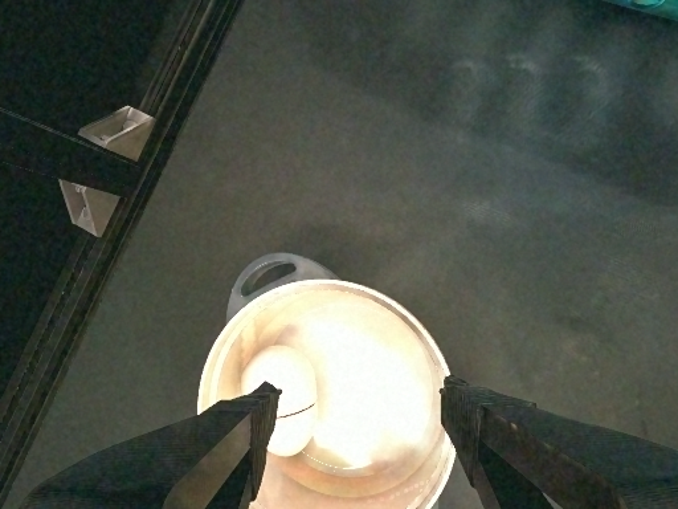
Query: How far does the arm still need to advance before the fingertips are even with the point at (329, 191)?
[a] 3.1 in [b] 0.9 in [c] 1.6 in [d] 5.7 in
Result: d
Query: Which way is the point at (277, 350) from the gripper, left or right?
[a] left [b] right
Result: a
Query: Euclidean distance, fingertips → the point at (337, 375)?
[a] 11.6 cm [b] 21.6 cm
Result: a
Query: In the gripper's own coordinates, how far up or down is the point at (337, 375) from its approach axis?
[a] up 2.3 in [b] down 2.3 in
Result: b
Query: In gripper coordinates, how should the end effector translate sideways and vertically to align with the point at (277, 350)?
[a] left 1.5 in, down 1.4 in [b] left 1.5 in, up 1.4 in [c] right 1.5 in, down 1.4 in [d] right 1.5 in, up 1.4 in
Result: a
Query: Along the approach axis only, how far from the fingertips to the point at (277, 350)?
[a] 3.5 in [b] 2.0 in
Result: a
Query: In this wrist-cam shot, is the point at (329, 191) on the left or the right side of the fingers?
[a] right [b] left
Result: b
